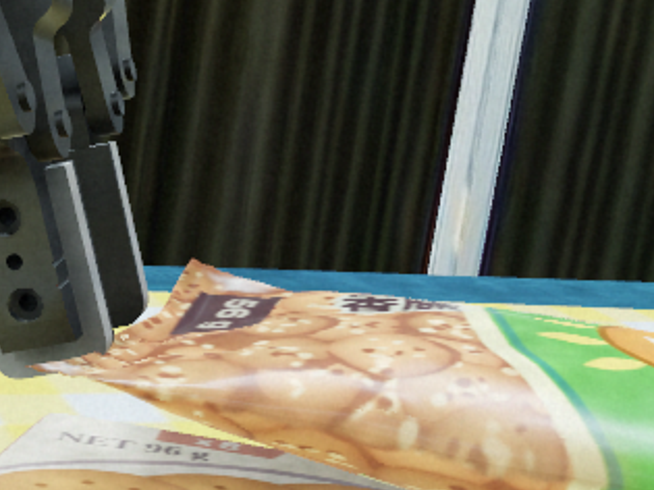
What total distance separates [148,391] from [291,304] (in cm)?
6.8

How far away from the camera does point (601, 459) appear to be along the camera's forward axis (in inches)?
9.33

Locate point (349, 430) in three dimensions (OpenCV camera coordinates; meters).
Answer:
(0.004, 0.031, 0.240)

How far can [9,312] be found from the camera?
10.06 inches

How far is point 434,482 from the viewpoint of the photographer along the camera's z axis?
0.24 metres

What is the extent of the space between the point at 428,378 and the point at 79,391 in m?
0.24

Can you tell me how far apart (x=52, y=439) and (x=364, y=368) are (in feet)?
0.28

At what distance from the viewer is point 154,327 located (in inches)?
11.49

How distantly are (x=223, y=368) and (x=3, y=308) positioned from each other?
0.137 feet

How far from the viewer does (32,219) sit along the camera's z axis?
0.826ft

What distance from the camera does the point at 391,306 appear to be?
11.64 inches

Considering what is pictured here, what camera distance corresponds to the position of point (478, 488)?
239mm

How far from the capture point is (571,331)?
279mm

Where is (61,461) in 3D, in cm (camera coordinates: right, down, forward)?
(-5.4, 4.4, 28.8)

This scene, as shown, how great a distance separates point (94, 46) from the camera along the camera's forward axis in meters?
0.29

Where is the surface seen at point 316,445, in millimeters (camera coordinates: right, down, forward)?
(-2, 34, 243)
